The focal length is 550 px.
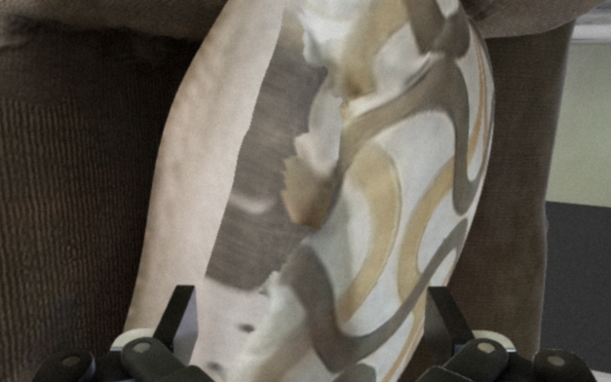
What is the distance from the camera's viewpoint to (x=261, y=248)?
22.8 centimetres

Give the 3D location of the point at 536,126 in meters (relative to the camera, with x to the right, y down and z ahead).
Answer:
(0.253, -0.071, 0.606)

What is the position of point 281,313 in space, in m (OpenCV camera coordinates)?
(-0.011, 0.053, 0.242)

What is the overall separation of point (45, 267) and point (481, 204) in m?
0.466

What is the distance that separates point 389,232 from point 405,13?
10.6 cm

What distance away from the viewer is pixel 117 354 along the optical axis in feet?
0.543

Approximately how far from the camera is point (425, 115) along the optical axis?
0.259 meters

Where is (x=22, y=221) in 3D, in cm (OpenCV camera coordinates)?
(-14.1, 1.5, 27.7)

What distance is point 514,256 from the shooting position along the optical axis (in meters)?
0.637

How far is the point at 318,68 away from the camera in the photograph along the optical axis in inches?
8.32

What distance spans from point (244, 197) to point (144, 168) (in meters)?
0.157

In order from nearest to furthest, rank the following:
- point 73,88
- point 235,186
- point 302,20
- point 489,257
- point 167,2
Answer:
point 302,20
point 235,186
point 167,2
point 73,88
point 489,257

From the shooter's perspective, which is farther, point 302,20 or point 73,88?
point 73,88

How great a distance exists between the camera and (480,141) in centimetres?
35.6

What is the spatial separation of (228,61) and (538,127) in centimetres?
48.0

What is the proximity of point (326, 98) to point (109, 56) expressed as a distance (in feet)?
0.547

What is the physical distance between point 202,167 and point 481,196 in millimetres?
449

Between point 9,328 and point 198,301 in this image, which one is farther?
point 9,328

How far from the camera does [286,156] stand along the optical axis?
21.9 cm

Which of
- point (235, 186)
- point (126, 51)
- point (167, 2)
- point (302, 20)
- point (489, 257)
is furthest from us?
point (489, 257)

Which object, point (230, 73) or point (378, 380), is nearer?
point (230, 73)

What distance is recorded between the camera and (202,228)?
0.232 metres

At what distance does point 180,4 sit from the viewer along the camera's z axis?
27.0cm
